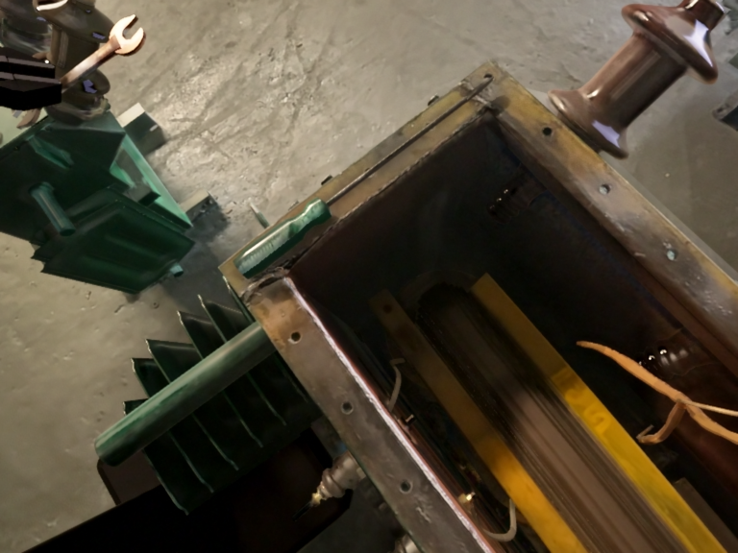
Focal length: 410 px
Is it more than 34 in from the camera to the surface at [491, 79]?
Nope.
I'm wondering how far the long wrench located at [84, 68] is from the long green handled screwdriver located at [259, 259]. Roughly is fine.
11 in
Please tell me the depth of the surface at [279, 492] as seen from the camera. Roughly is fine.
It's about 45 in away.
Is the gap between the camera and the long wrench located at [84, 68] smaller than 37 in?
Yep.
Which one is less deep in the scene, the long green handled screwdriver located at [259, 259] or the surface at [324, 517]?
The nearer one is the long green handled screwdriver located at [259, 259].
what is distance of the surface at [135, 477] to the camera
Roughly is fine.
The surface at [135, 477] sits about 46 in away.
